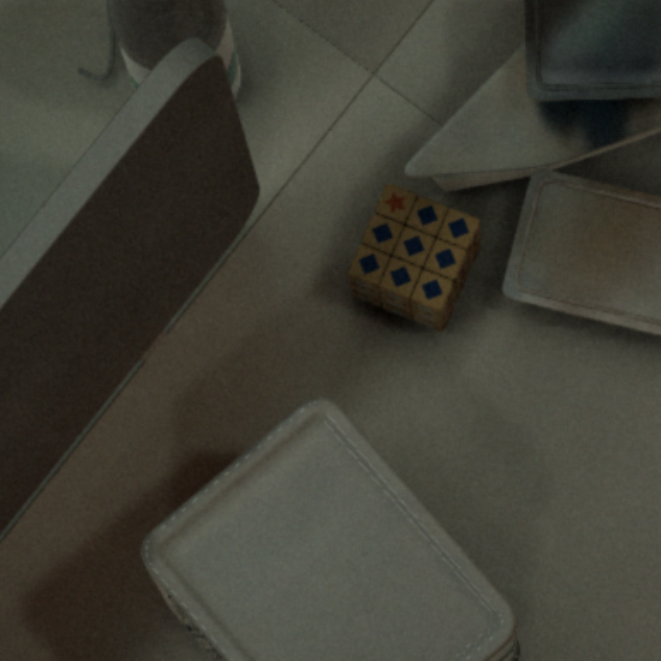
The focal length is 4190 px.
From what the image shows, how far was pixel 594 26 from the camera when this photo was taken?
230.5 cm

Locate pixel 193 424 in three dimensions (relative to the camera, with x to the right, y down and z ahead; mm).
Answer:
(-78, 54, 2383)

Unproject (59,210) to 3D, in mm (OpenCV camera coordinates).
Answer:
(-133, -59, 2059)

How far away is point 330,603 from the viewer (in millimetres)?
2201

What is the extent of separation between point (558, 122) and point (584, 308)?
4.22 inches

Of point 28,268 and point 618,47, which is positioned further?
point 618,47

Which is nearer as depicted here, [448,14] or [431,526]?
[431,526]

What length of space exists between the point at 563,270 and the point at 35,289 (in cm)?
39.4

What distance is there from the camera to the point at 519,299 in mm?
2357

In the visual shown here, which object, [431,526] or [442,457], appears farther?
[442,457]

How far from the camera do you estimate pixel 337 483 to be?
2.214 meters

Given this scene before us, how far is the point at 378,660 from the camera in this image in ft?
7.197

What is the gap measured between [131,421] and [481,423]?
199 millimetres

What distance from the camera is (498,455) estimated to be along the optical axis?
2372 mm

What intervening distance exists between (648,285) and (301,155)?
0.218 meters

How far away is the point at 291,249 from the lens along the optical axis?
240.3 centimetres

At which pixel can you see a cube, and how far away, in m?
(430,253), 2.340 m

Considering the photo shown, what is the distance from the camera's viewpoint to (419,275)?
2.338 metres
